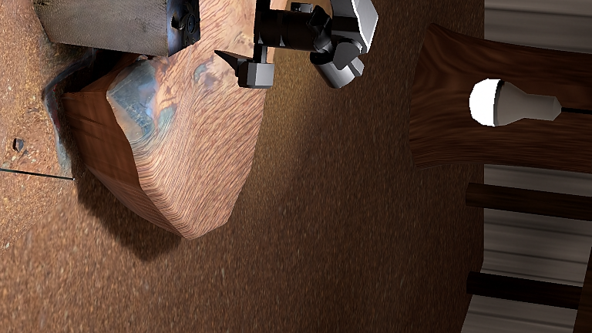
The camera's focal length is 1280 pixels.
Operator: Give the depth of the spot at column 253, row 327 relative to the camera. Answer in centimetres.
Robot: 326 centimetres
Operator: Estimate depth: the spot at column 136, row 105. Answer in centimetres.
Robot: 206 centimetres
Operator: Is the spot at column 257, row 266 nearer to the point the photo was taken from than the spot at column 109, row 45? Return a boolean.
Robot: false
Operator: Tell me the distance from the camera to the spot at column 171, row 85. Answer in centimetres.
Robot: 219 centimetres
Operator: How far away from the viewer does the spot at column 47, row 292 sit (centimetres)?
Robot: 218 centimetres
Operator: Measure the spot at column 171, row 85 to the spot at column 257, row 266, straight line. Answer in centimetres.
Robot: 112 centimetres
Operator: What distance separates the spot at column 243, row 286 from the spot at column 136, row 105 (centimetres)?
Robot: 116 centimetres
